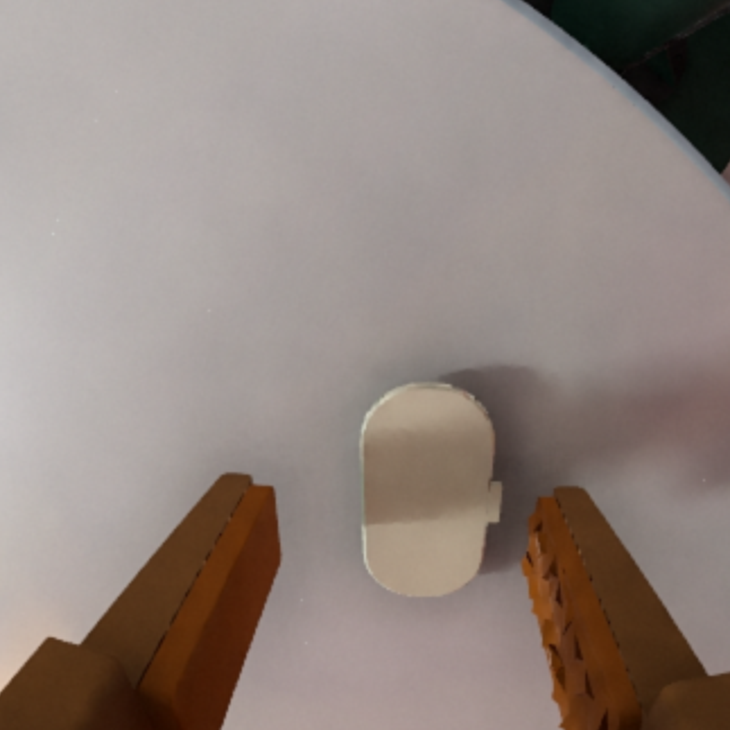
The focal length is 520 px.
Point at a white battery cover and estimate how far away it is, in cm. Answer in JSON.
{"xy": [421, 489], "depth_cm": 7.1}
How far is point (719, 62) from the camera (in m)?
0.513
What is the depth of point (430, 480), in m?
0.070
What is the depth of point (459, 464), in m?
0.070
